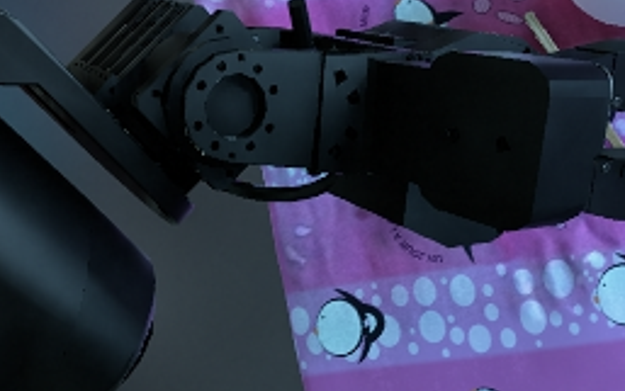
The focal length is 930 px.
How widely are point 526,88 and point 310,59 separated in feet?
0.241

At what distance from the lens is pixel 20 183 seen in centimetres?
28.8

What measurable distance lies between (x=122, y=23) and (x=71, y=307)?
11.1 cm

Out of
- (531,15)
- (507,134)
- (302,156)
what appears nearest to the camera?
(507,134)

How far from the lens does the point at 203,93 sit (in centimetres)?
28.0

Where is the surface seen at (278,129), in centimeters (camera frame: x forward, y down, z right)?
(29.5, -2.1, -1.1)

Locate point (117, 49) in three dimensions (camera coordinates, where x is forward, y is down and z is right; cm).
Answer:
(32.5, -5.0, -6.7)

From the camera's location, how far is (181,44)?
0.958 ft

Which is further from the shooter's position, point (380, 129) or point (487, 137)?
point (380, 129)

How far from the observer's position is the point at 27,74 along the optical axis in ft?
0.885

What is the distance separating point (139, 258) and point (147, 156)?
4.8 cm

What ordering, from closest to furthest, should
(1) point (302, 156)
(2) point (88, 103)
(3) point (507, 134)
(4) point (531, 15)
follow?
(3) point (507, 134)
(2) point (88, 103)
(1) point (302, 156)
(4) point (531, 15)

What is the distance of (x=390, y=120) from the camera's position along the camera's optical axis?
0.300 metres

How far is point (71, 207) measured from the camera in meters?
0.304

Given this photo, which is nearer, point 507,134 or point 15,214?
point 507,134

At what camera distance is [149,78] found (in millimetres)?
285

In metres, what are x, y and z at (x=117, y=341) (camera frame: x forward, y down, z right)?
(0.305, 0.048, -0.064)

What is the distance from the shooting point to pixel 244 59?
284 mm

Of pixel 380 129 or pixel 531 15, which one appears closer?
pixel 380 129

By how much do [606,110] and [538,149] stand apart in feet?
0.089

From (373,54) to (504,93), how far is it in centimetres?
5.8

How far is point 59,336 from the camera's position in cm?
29.3
